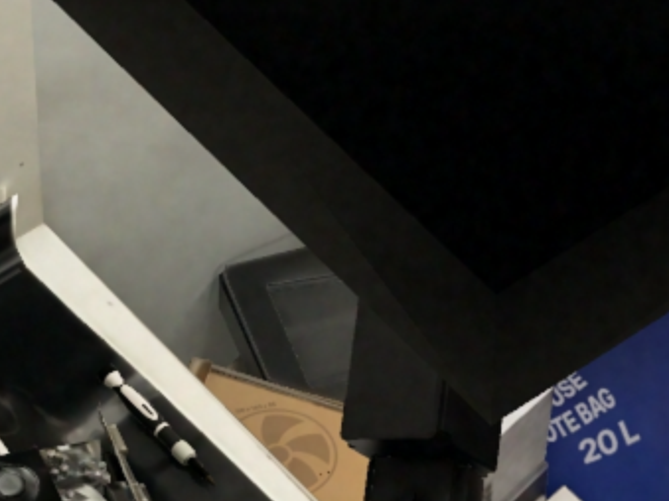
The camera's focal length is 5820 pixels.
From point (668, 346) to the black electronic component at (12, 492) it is 0.98 m.
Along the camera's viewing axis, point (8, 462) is 4.48 m out.
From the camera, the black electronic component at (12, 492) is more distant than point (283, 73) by 1.81 m.
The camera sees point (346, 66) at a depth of 2.66 m.
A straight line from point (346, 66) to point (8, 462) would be 1.86 m long.
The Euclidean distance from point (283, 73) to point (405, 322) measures 0.13 m.
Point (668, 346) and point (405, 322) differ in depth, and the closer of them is point (405, 322).
